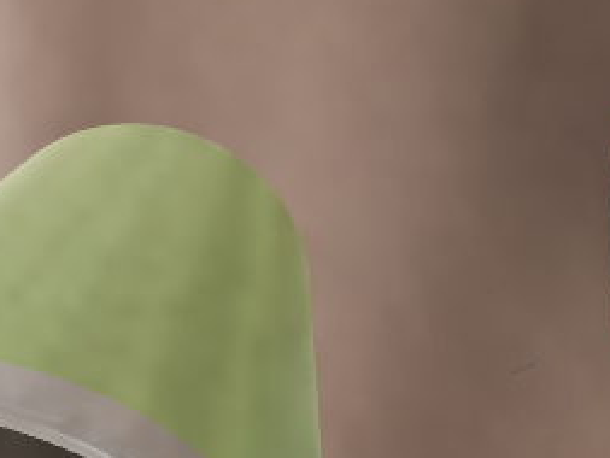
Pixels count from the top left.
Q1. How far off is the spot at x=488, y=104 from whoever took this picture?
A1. 0.359 metres.

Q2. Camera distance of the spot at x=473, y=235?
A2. Around 0.384 metres.

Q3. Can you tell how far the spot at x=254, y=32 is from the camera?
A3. 0.451 metres.

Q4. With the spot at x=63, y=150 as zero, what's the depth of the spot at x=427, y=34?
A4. Estimated 0.213 metres.

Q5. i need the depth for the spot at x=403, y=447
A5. Maybe 0.454 metres.

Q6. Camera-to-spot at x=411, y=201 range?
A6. I'd say 0.404 metres.

